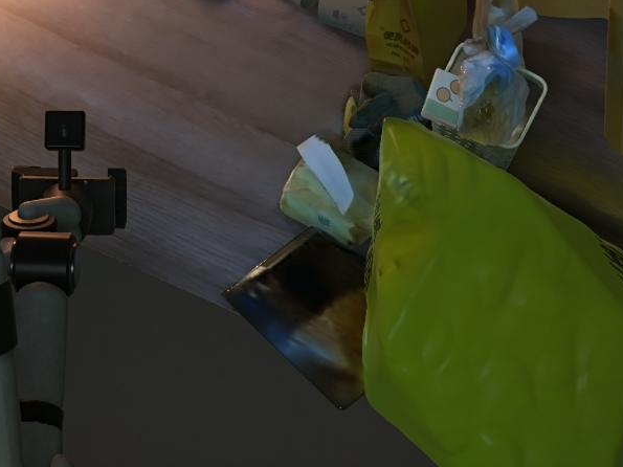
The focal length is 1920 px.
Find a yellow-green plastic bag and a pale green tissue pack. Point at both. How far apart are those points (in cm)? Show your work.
Yellow-green plastic bag: pixel (495, 288), depth ~ 202.5 cm
Pale green tissue pack: pixel (341, 201), depth ~ 221.9 cm
Difference in the image plane ~ 18.3 cm
Depth difference = 221.9 - 202.5 = 19.4 cm
Total distance = sqrt(difference in the image plane**2 + depth difference**2) = sqrt(18.3**2 + 19.4**2) = 26.7 cm
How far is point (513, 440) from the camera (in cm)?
204.9
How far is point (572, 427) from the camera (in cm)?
205.5
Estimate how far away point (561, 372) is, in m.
2.043
